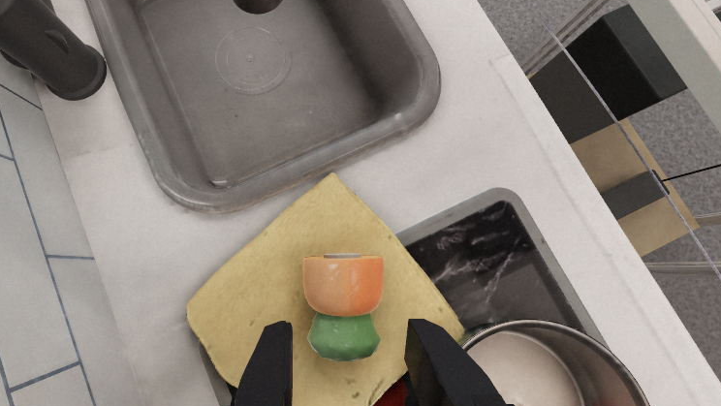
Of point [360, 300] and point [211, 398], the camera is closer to point [360, 300].
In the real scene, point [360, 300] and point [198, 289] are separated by 9 cm, point to point.
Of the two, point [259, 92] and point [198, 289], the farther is point [259, 92].
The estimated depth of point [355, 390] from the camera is 18 cm.
